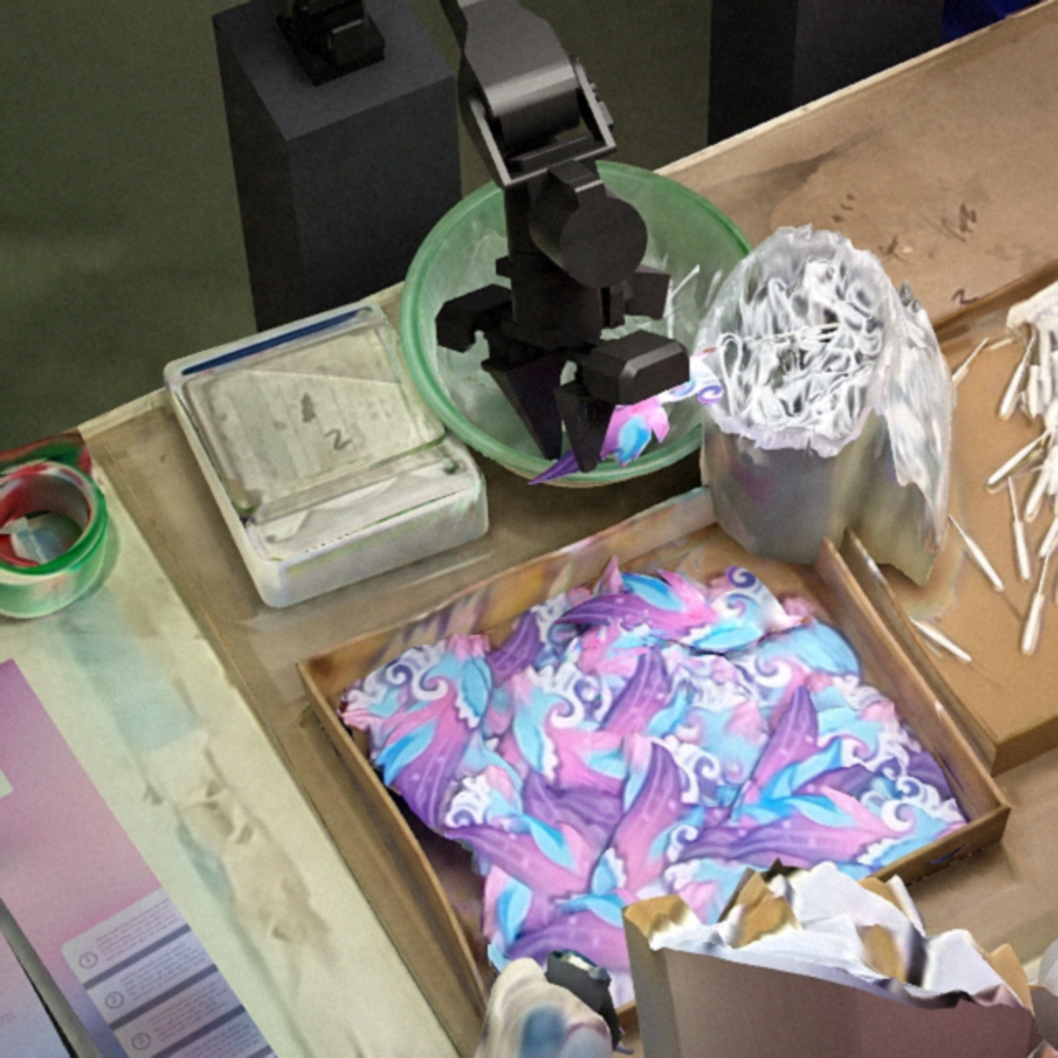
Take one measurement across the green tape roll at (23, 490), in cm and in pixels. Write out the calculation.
Actual size ~ 12.9 cm
Edge pixels: (53, 435), (53, 611)
Size in pixels = 611 - 435 = 176 px
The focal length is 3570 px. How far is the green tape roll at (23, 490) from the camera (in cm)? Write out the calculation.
Distance = focal length * actual size / size in pixels = 3570 * 12.9 / 176 = 261.7 cm
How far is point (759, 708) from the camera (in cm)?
251.6
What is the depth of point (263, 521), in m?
2.543
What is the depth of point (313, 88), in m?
2.699
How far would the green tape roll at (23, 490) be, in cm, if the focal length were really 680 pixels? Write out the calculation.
Distance = focal length * actual size / size in pixels = 680 * 12.9 / 176 = 49.8 cm
